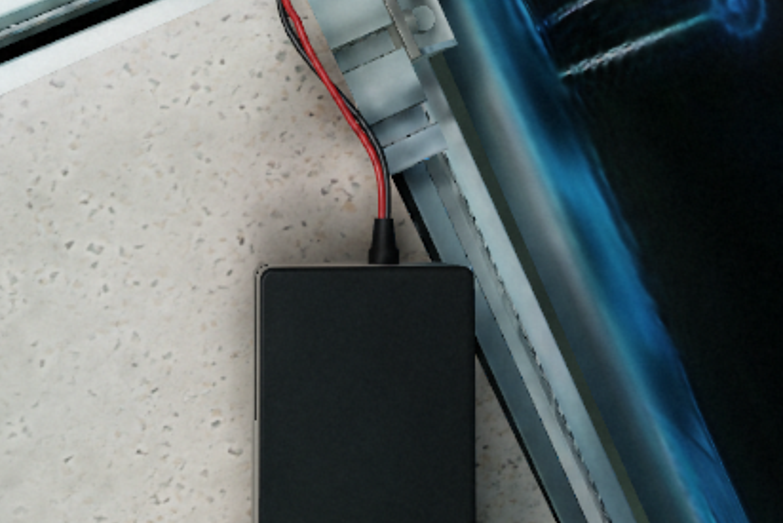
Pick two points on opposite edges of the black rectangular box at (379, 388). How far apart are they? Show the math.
Real size ~ 6.4 cm
Opposite edges: (253, 388), (474, 388)
Size in the image = 474 - 253 = 221 px
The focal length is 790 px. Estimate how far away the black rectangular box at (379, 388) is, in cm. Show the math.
Depth = focal length * real size / size in the image = 790 * 6.4 / 221 = 22.9 cm
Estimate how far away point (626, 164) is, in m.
0.262
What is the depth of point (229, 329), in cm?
24.9
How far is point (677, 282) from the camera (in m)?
0.263
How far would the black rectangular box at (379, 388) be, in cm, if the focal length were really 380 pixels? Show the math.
Depth = focal length * real size / size in the image = 380 * 6.4 / 221 = 11.0 cm
